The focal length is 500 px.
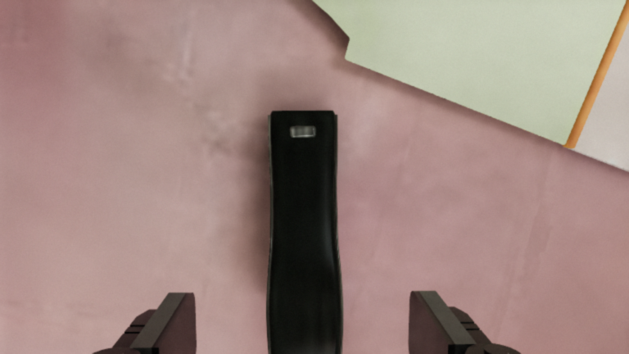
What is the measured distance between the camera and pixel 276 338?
0.201 metres

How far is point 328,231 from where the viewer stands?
20.2 centimetres

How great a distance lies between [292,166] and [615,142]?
16.0cm

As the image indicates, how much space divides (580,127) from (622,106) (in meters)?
0.022

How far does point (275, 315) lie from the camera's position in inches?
7.93

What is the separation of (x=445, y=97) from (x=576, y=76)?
6.4cm

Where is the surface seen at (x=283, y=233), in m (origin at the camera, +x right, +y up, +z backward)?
(-0.012, -0.023, -0.201)

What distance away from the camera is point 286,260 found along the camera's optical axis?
0.200m

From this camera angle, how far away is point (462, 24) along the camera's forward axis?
0.748ft

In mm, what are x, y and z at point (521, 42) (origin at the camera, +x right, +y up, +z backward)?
(96, 62, -231)

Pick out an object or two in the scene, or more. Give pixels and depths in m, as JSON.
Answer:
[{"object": "black stapler", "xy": [300, 319], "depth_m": 0.201}]

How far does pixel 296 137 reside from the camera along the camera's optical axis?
0.207 m

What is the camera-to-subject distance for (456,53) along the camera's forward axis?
0.754 feet

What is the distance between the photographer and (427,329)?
0.130m

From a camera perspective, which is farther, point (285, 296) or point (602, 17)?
point (602, 17)

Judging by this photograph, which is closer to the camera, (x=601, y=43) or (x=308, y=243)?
(x=308, y=243)

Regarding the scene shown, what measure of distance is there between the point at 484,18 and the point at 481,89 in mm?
32
